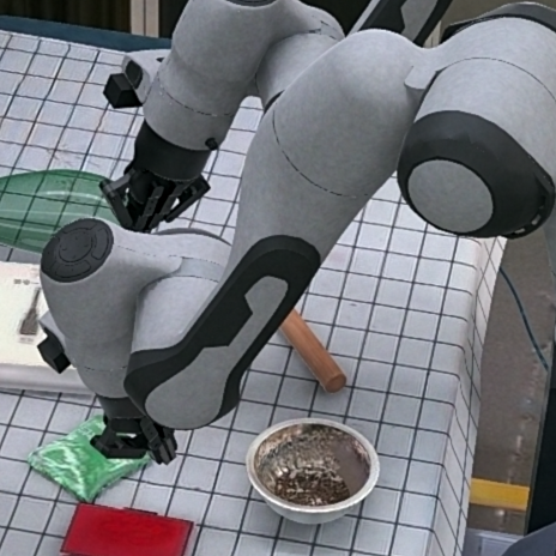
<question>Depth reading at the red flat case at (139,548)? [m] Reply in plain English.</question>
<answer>As far as I can tell, the red flat case at (139,548) is 2.25 m from the camera.</answer>
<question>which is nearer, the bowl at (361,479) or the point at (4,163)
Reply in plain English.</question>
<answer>Looking at the bowl at (361,479) and the point at (4,163), what sits nearer the lens is the bowl at (361,479).</answer>
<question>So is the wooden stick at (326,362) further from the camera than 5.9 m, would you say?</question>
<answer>No</answer>
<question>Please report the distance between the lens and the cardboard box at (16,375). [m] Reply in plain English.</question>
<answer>The picture puts the cardboard box at (16,375) at a depth of 2.42 m.</answer>
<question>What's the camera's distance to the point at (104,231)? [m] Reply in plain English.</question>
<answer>The point at (104,231) sits 1.99 m from the camera.</answer>
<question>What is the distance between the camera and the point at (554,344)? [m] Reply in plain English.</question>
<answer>The distance from the camera to the point at (554,344) is 2.53 m.</answer>
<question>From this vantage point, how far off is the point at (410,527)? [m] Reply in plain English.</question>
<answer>Relative to the camera, the point at (410,527) sits at a depth of 2.30 m.</answer>
